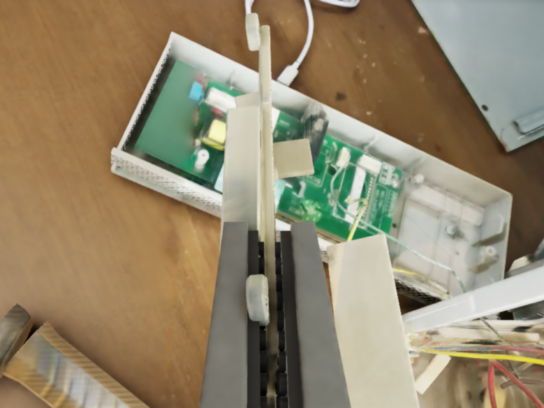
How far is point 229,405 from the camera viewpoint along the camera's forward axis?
0.270ft

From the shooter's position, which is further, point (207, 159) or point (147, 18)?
point (147, 18)

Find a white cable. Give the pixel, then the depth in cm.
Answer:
[287,75], 43.2 cm

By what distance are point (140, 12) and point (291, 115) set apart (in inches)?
5.25

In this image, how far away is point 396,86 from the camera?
47.7cm

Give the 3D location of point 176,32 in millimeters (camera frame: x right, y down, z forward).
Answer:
(-69, -125, 422)

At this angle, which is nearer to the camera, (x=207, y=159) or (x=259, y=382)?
(x=259, y=382)

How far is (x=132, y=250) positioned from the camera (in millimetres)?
352

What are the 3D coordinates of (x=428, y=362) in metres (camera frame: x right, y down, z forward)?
(0.098, 0.099, 0.369)

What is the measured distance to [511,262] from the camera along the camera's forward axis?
1.480 feet

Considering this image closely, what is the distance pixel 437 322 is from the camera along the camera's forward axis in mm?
313

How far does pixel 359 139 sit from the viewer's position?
419 millimetres

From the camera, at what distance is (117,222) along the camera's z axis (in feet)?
1.166

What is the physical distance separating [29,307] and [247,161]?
0.807 feet

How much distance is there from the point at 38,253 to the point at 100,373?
8.5 centimetres

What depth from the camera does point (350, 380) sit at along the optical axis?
0.563 ft

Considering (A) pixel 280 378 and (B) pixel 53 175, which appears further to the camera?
(B) pixel 53 175

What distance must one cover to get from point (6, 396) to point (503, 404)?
0.980 feet
